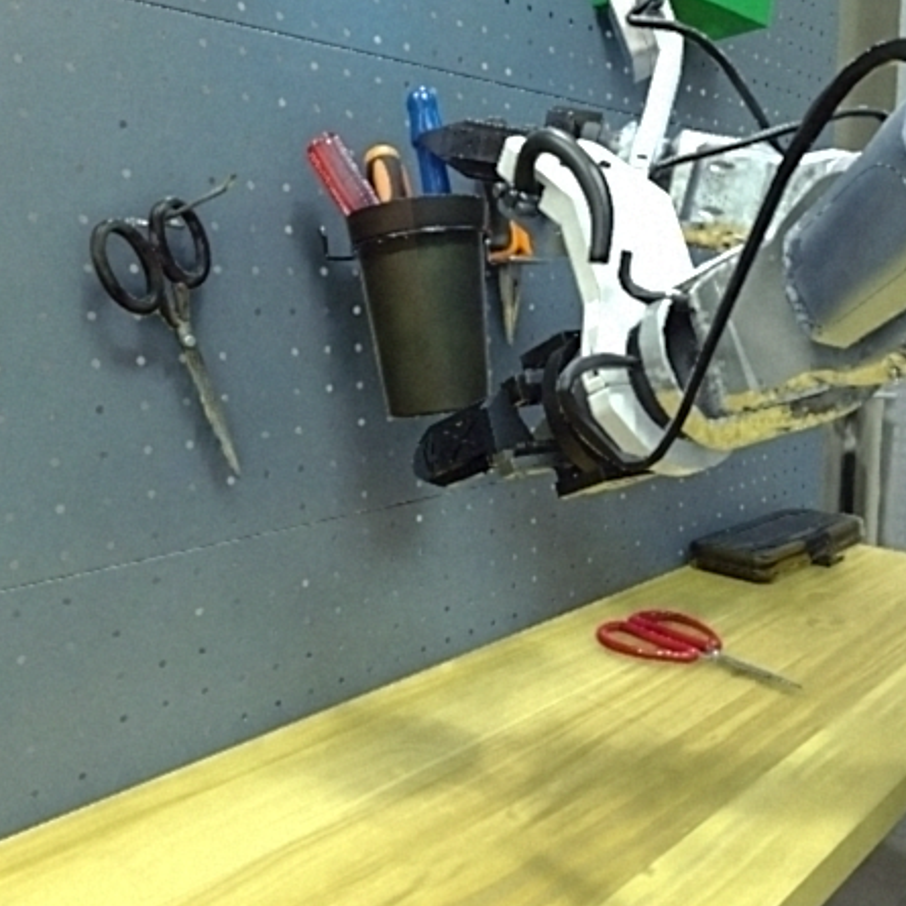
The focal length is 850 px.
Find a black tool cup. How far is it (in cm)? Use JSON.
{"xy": [440, 345], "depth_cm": 47.8}
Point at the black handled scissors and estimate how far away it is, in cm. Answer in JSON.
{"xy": [165, 263], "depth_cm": 44.5}
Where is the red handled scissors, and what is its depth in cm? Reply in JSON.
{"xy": [670, 646], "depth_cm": 64.8}
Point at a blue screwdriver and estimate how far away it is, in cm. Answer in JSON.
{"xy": [416, 100], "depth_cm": 49.3}
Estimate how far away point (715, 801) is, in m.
0.460
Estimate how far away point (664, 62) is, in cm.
44.9
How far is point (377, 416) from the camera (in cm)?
58.4
